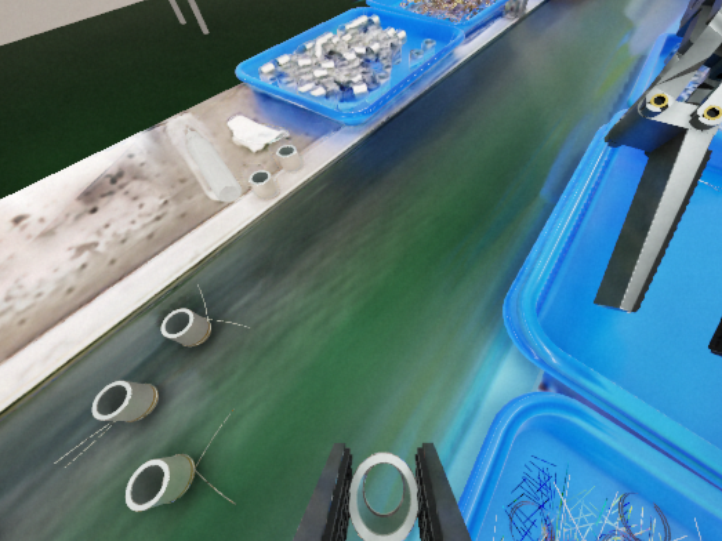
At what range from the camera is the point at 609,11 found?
22.87 inches

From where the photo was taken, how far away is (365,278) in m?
0.28

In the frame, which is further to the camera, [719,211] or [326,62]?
[326,62]

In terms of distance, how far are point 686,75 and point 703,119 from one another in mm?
21

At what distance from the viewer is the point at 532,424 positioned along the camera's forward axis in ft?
0.60

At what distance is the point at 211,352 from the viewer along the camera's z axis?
262mm

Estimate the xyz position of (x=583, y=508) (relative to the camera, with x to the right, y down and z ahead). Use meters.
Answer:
(0.146, 0.151, 0.172)

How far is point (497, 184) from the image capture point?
0.33 metres

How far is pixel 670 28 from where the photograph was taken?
520 mm

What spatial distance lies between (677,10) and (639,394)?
1072mm

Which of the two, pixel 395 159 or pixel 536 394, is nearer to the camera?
pixel 536 394

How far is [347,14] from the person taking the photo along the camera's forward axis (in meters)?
0.54

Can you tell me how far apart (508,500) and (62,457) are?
1.016 feet

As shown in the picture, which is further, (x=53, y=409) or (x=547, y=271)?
(x=53, y=409)

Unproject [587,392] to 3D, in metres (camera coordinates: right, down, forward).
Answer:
(0.157, 0.081, 0.176)

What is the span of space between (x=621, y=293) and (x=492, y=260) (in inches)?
7.16

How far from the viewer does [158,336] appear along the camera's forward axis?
0.28 m
